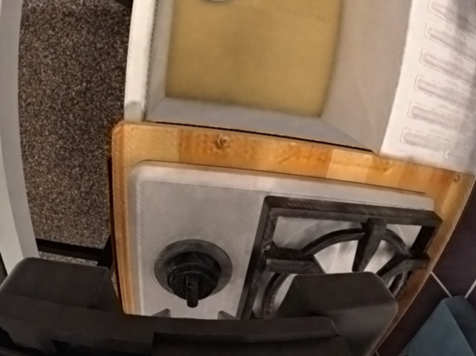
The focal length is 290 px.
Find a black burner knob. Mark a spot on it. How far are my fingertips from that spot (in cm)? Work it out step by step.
Where the fingertips would meet: pixel (194, 316), depth ≈ 15.1 cm
Black burner knob: pixel (196, 280), depth ≈ 15.6 cm
Ahead = object depth - fingertip depth = 15.6 - 15.1 = 0.5 cm
Right of the fingertips ≈ 0.1 cm
Down from the fingertips ≈ -2.0 cm
Distance = √(ahead² + right² + down²) = √(0.5² + 0.1² + (-2.0)²) = 2.1 cm
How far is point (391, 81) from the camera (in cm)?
15.2
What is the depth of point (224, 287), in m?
0.184
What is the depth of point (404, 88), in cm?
14.7
